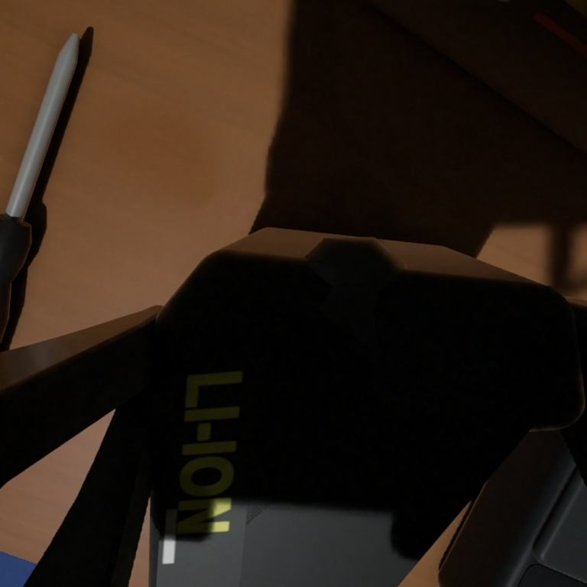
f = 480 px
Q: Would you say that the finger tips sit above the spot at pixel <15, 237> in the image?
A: no
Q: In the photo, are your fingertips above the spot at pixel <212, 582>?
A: yes
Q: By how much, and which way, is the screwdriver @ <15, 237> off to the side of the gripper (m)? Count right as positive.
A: -0.093
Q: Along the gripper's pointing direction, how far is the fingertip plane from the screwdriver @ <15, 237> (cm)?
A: 5.0
